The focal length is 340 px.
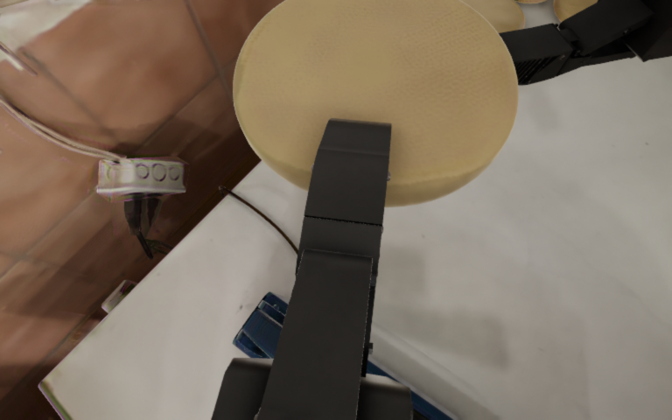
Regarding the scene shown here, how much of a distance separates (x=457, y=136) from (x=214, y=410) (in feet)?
0.461

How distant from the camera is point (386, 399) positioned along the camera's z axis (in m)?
0.092

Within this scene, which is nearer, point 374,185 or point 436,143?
point 374,185

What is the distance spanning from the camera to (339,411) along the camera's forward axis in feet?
0.263

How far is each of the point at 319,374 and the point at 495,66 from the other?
16.7 centimetres

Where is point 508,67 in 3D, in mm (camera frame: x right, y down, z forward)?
(87, -72, 172)

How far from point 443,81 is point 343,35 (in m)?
0.061

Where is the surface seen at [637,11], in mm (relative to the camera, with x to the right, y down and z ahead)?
(185, -122, 209)

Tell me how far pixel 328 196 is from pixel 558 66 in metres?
0.206

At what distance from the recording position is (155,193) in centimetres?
51.4

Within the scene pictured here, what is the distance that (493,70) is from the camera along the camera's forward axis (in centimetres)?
17.1

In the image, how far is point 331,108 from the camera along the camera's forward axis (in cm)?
16.5

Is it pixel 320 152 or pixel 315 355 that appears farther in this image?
pixel 320 152

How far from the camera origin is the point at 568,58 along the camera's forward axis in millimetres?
221

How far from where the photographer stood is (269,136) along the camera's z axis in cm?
16.0

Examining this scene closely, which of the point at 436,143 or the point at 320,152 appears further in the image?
the point at 436,143

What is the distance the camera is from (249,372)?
97 mm

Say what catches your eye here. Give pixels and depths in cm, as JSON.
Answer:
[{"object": "white power strip", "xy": [159, 176], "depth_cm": 50.6}, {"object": "power cord", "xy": [288, 239], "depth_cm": 43.6}]
